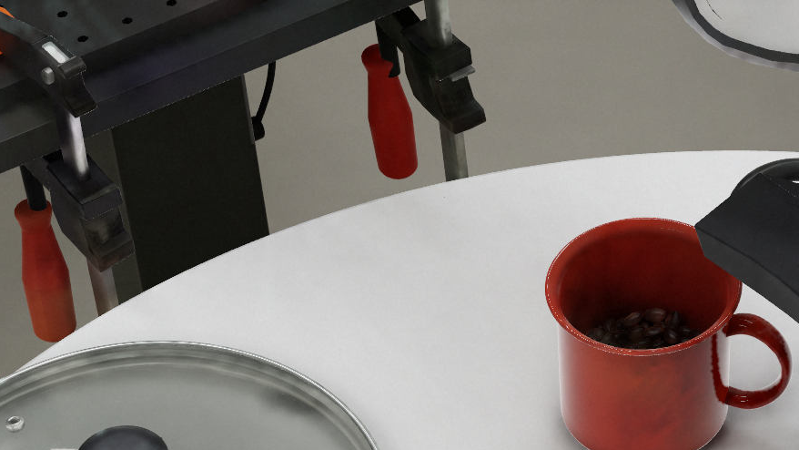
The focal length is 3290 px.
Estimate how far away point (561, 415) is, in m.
1.582
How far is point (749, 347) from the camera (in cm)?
160.2
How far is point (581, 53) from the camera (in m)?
2.953
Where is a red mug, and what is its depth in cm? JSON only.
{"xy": [642, 412], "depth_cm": 152.5}
